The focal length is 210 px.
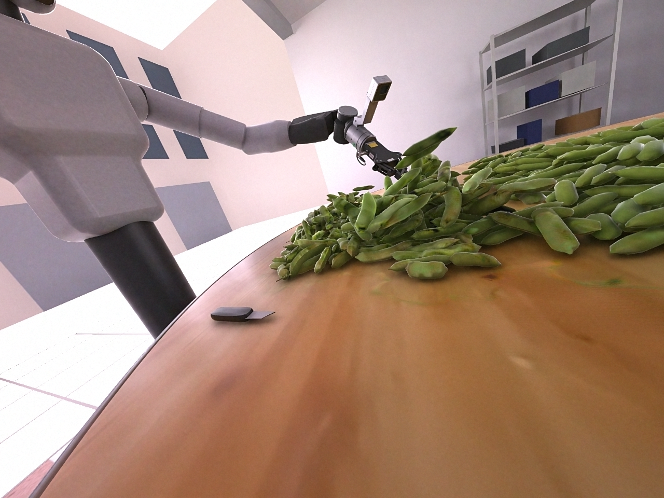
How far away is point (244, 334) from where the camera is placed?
15.3 centimetres

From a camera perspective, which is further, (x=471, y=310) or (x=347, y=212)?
(x=347, y=212)

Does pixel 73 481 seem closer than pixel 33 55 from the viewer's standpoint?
Yes

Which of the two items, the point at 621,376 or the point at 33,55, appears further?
the point at 33,55

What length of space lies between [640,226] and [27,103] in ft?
2.491

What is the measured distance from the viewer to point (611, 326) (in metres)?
0.083

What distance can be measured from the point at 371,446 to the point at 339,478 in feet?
0.043

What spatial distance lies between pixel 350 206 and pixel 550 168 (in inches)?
10.13

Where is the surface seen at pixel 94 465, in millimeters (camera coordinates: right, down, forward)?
(-107, 97, 92)

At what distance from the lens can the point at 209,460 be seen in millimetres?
80

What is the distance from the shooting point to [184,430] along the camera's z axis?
9.5 cm

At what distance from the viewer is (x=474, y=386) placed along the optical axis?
0.077m

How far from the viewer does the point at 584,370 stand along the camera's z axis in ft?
0.235

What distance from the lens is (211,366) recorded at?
0.431 ft

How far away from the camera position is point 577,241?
126mm

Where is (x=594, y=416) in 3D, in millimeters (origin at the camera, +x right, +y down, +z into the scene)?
(77, 49, 60)

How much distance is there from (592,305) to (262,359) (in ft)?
0.550

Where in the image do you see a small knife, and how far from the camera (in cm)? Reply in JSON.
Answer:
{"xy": [247, 313], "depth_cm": 16.8}
